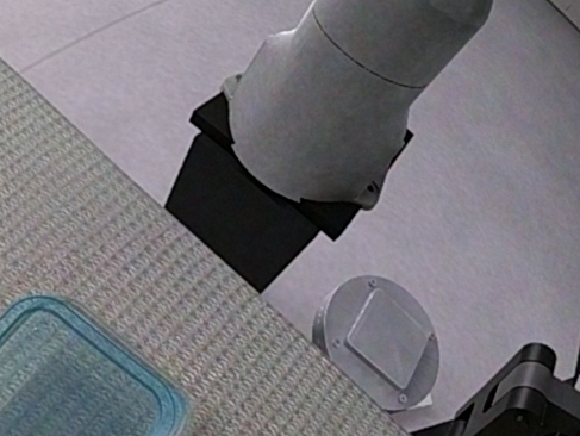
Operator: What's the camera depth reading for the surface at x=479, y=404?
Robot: 14.8 centimeters
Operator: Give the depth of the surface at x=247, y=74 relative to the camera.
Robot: 44.1 centimeters
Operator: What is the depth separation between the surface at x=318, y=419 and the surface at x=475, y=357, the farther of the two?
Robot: 111.7 centimeters
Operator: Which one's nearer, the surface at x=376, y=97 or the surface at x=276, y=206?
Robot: the surface at x=376, y=97
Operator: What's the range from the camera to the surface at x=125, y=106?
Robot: 138.1 centimeters
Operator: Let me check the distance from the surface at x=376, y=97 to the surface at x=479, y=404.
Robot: 26.2 centimeters
